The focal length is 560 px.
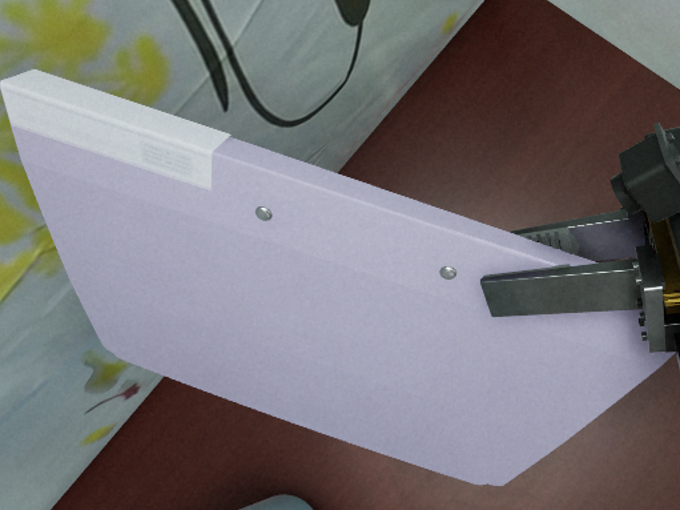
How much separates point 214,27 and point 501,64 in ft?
1.243

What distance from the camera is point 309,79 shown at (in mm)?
467

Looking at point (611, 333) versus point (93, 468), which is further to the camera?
point (93, 468)

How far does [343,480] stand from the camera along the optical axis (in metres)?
0.590

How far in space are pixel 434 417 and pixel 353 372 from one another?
65 millimetres

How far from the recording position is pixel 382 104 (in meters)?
0.631

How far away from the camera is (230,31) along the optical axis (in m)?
0.370

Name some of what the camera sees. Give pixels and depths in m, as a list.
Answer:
- purple folder (125,207): 0.280 m

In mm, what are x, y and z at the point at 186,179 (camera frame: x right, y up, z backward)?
(-67, 33, -256)

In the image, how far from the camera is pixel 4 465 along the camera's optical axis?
1.706ft

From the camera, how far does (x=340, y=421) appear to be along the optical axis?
0.404m

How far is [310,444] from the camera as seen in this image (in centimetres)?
60.6

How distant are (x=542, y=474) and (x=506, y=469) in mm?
185

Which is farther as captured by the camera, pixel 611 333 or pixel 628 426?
pixel 628 426

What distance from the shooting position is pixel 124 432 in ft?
2.182

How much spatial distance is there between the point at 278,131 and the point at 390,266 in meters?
0.265

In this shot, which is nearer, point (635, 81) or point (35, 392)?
point (35, 392)

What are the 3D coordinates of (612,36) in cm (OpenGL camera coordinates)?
(32.0, 25.5, -63.5)
